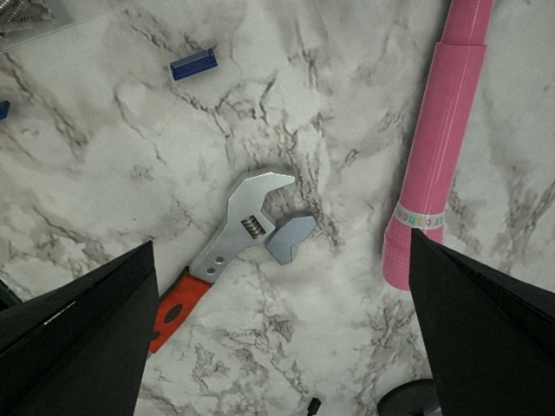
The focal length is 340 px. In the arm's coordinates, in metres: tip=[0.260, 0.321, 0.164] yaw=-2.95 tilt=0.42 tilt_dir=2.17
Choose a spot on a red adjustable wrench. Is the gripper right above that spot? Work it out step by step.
Red adjustable wrench: at (244, 211)
Going straight down, the gripper lands at: (238, 104)
Gap right in the picture ≈ -0.001 m
Gap up in the picture ≈ -0.079 m
Picture right, in the arm's axes = (cos(yaw), sin(yaw)) = (cos(-2.95), sin(-2.95)) = (-0.982, -0.190)
Picture up, in the arm's axes = (-sin(yaw), cos(yaw)) = (0.190, -0.982)
Move = gap right × picture right + gap up × picture up = -0.001 × (-0.982, -0.190) + (-0.079) × (0.190, -0.982) = (-0.014, 0.078) m
Target = tip + move = (0.260, 0.321) + (-0.014, 0.078) = (0.246, 0.399) m
Distance to move = √((-0.014)² + 0.078²) = 0.079 m
Lined up (within 0.02 m)? 0.079 ≥ 0.02, so no
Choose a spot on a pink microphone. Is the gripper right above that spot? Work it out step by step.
Pink microphone: at (451, 77)
Going straight down, the gripper lands at: (238, 104)
Gap right in the picture ≈ 0.134 m
Gap up in the picture ≈ 0.019 m
Picture right, in the arm's axes = (cos(yaw), sin(yaw)) = (cos(-2.95), sin(-2.95)) = (-0.982, -0.190)
Picture up, in the arm's axes = (-sin(yaw), cos(yaw)) = (0.190, -0.982)
Move = gap right × picture right + gap up × picture up = 0.134 × (-0.982, -0.190) + 0.019 × (0.190, -0.982) = (-0.128, -0.044) m
Target = tip + move = (0.260, 0.321) + (-0.128, -0.044) = (0.132, 0.277) m
Distance to move = √((-0.128)² + (-0.044)²) = 0.135 m
Lined up (within 0.02 m)? 0.135 ≥ 0.02, so no
